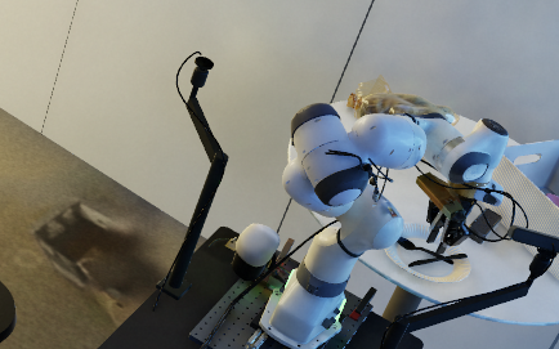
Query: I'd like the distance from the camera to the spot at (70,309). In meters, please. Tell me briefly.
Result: The spot at (70,309) has a depth from the camera of 4.38 m.
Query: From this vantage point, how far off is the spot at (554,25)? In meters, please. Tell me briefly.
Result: In this image, the depth of the spot at (554,25) is roughly 4.00 m.
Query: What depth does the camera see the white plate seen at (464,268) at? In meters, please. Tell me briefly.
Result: The depth of the white plate seen at (464,268) is 3.29 m.
